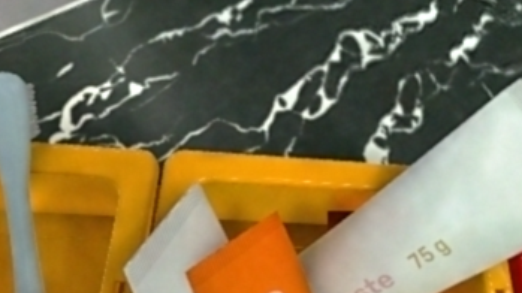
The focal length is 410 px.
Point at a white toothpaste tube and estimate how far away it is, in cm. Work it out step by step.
Location: (447, 201)
Endpoints: (421, 158), (479, 271)
Size in the image = √((479 − 421)² + (271 − 158)²) = 127 px
Physical size ≈ 4.1 cm
Depth = focal length × physical size / size in the image = 410 × 4.1 / 127 = 13.2 cm
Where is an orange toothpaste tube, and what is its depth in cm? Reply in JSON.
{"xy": [247, 287], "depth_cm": 12.3}
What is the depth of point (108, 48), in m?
0.237
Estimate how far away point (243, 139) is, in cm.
22.8
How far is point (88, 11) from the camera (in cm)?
24.5
